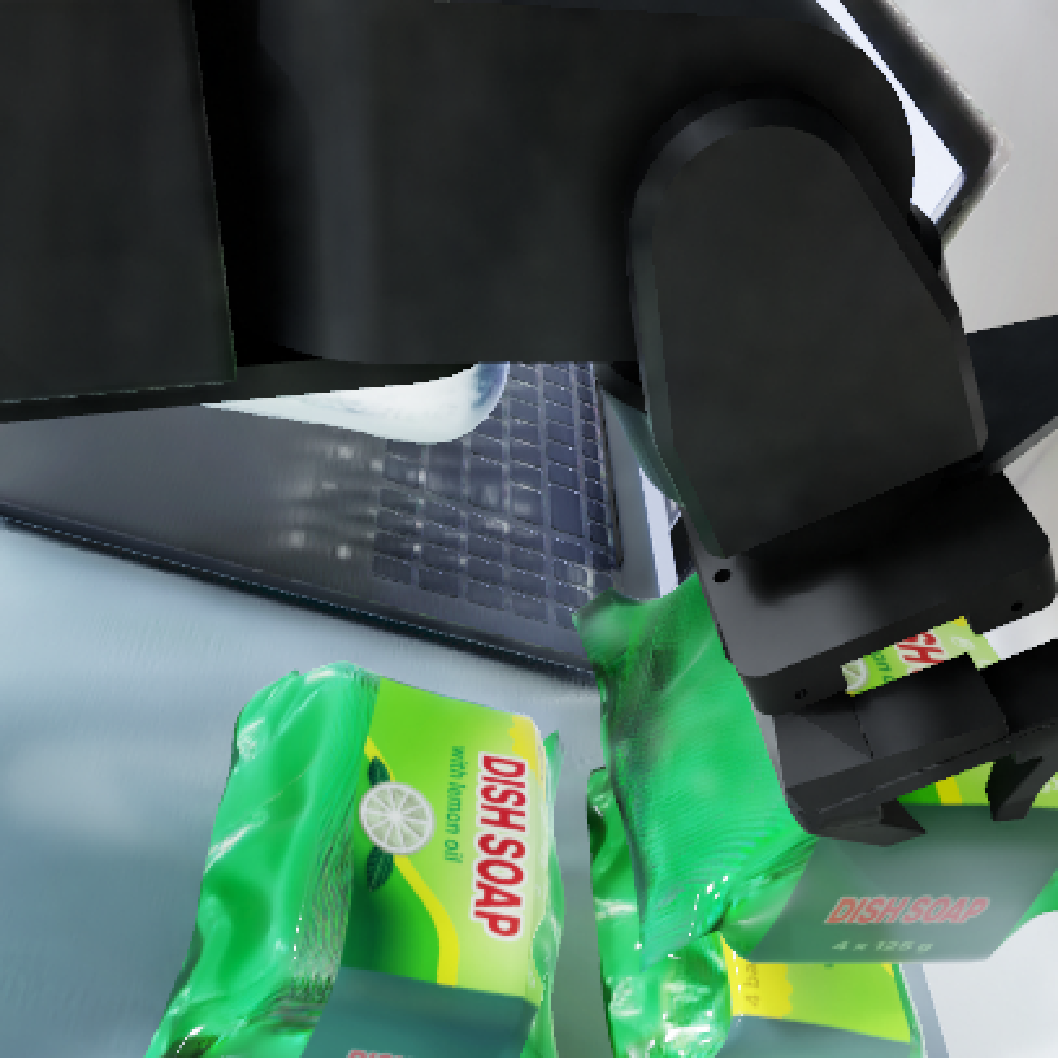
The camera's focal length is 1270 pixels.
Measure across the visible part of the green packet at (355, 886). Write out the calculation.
Actual size ≈ 10.3 cm
Edge pixels: (205, 862), (564, 921)
Size in pixels = √((564 − 205)² + (921 − 862)²) = 364 px
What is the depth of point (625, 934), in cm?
38.1
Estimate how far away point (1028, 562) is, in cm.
24.1
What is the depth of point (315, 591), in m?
0.472
